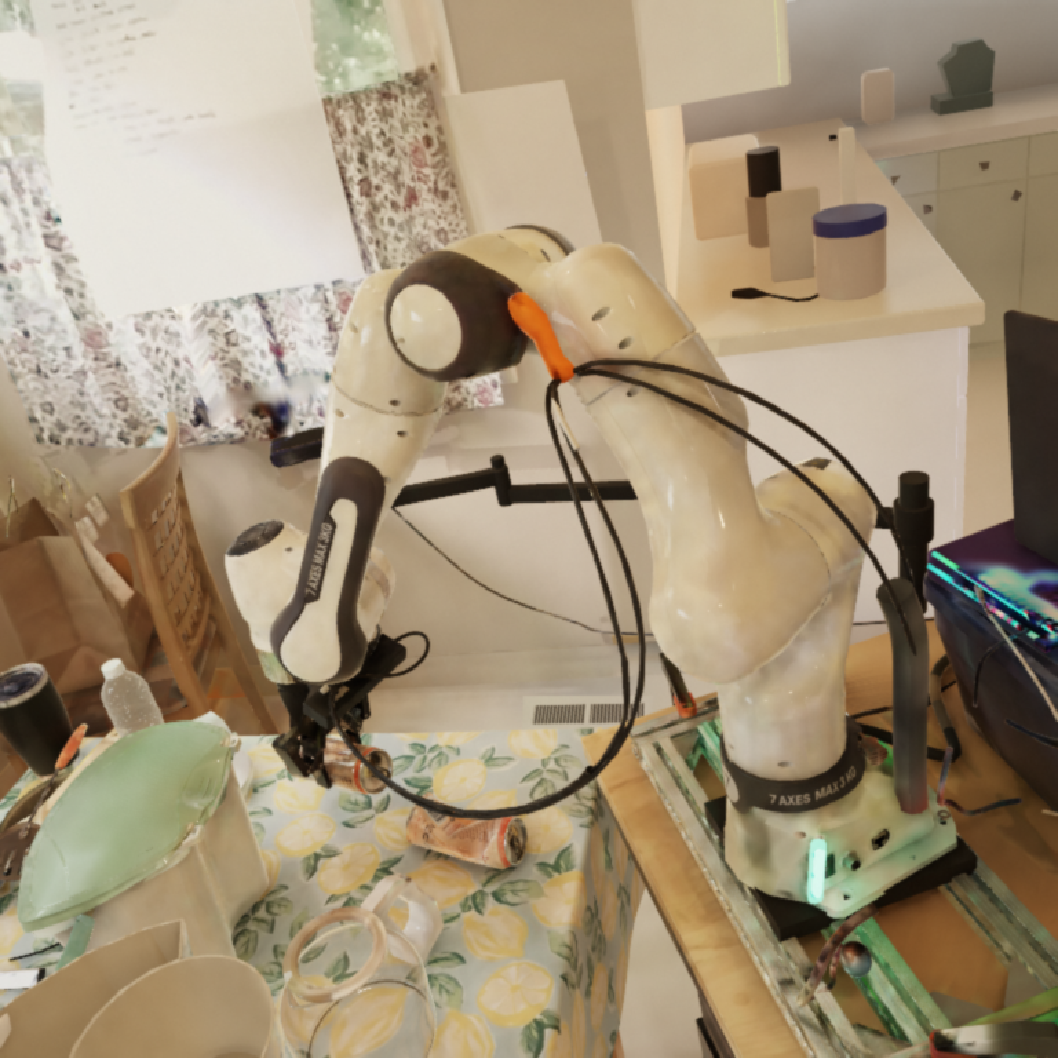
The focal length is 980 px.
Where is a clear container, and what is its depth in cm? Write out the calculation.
Location: (328, 1014)
Edges: (282, 965), (422, 965)
Span in pixels = 422 − 282 = 140 px
True span ≈ 13.6 cm
Depth = focal length × true span ÷ span in pixels = 980 × 13.6 ÷ 140 = 95.2 cm
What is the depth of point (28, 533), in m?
2.318
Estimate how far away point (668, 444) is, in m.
0.759
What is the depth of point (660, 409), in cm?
75.5
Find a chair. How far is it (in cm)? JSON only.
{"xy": [181, 642], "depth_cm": 214.0}
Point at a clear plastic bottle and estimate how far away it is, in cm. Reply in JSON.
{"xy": [137, 699], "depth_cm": 137.6}
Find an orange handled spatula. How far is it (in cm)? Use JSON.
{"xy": [28, 830], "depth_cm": 129.6}
